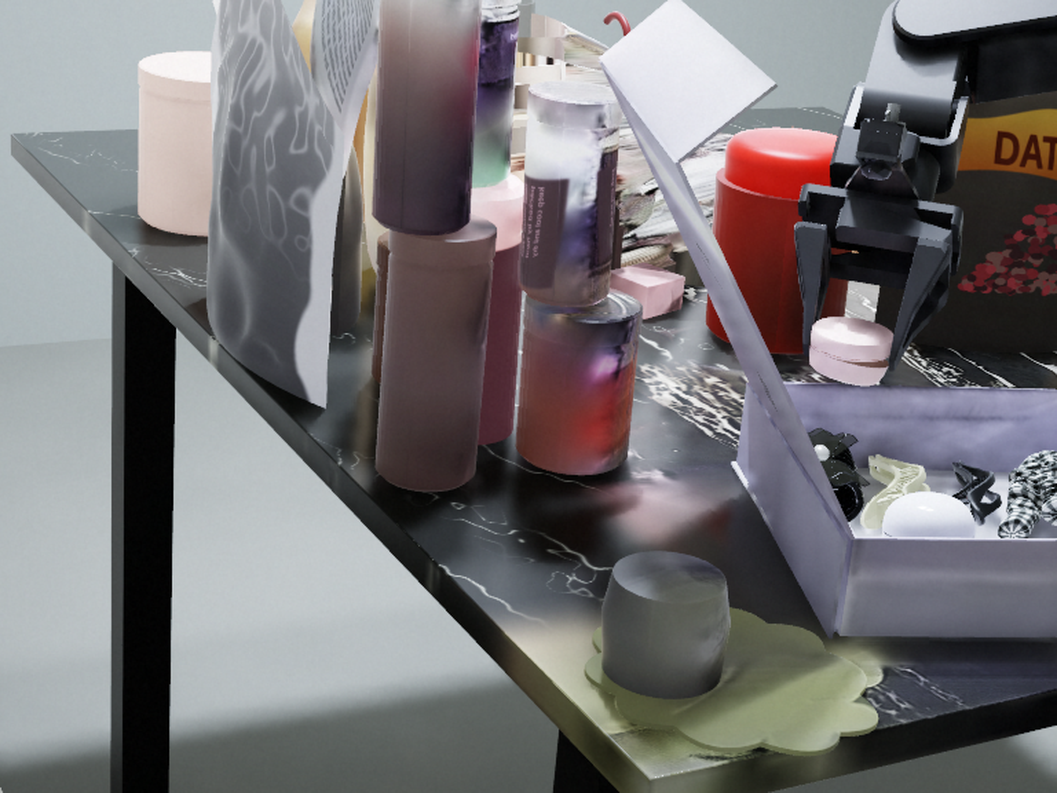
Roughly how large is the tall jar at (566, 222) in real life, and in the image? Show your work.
True size: about 10.8 cm
Edges: (561, 306), (573, 130)
Size in the image = sqrt((573 - 561)^2 + (306 - 130)^2) = 176 px
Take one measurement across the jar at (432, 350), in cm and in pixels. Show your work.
True size: about 6.1 cm
Edges: (382, 348), (485, 354)
Size in the image = sqrt((485 - 382)^2 + (354 - 348)^2) = 103 px
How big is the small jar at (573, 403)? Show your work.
True size: about 7.0 cm
Edges: (518, 398), (631, 409)
Size in the image = sqrt((631 - 518)^2 + (409 - 398)^2) = 114 px
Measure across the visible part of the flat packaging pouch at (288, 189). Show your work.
True size: about 23.1 cm
Edges: (281, 387), (294, 36)
Size in the image = sqrt((294 - 281)^2 + (387 - 36)^2) = 351 px
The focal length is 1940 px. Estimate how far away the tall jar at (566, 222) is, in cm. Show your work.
Distance from the camera = focal length * true size / size in the image = 1940 * 10.8 / 176 = 119.0 cm
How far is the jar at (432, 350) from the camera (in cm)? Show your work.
Distance from the camera = focal length * true size / size in the image = 1940 * 6.1 / 103 = 114.9 cm
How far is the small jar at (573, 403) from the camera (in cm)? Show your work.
Distance from the camera = focal length * true size / size in the image = 1940 * 7.0 / 114 = 119.1 cm
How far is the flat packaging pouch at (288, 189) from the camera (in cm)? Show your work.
Distance from the camera = focal length * true size / size in the image = 1940 * 23.1 / 351 = 127.7 cm
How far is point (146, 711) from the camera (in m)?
2.006
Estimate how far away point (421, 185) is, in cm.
108.8
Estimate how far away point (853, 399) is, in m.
1.227
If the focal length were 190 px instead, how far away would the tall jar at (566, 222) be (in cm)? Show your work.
Distance from the camera = focal length * true size / size in the image = 190 * 10.8 / 176 = 11.7 cm
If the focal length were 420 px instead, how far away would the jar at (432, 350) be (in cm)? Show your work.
Distance from the camera = focal length * true size / size in the image = 420 * 6.1 / 103 = 24.9 cm
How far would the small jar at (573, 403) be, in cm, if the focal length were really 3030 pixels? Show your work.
Distance from the camera = focal length * true size / size in the image = 3030 * 7.0 / 114 = 186.1 cm
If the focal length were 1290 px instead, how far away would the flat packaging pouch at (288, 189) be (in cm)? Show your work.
Distance from the camera = focal length * true size / size in the image = 1290 * 23.1 / 351 = 84.9 cm
